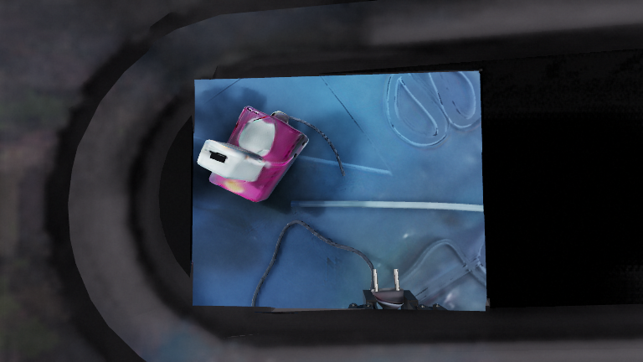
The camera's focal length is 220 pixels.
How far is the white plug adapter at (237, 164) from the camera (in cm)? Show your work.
Real size ~ 5.7 cm
Edges: (201, 150), (258, 172)
Size in the image = sqrt((258 - 201)**2 + (172 - 150)**2) = 61 px
Depth = focal length * real size / size in the image = 220 * 5.7 / 61 = 20.6 cm
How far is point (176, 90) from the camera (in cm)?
2.0
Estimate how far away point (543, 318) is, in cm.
1.7
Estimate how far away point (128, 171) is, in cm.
2.0
